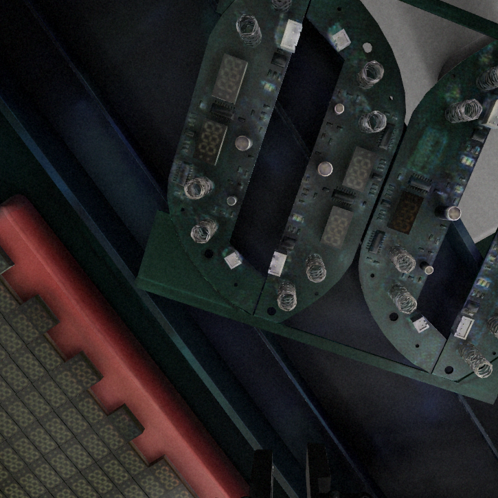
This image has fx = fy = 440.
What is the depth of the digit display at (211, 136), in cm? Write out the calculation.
Physical size ≈ 1.8 cm
Edges: (203, 161), (216, 122)
Size in pixels = √((216 - 203)² + (161 - 122)²) = 41 px
Depth = focal length · physical size / size in pixels = 440 · 1.8 / 41 = 19.3 cm
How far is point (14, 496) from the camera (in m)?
0.24
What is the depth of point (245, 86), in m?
0.20
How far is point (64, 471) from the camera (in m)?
0.24
